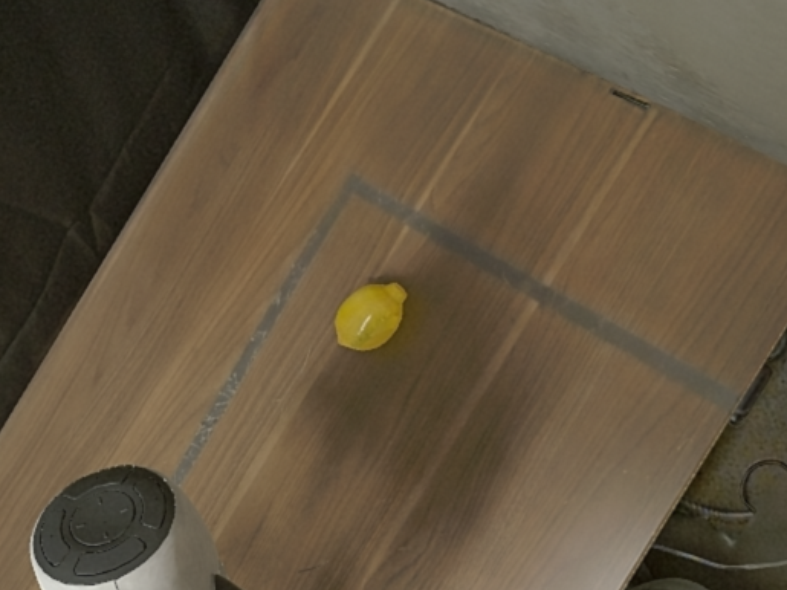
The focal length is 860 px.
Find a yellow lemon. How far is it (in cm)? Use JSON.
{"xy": [376, 312], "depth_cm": 88.7}
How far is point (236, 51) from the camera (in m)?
1.089
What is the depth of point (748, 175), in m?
0.837
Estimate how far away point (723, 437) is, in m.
1.616
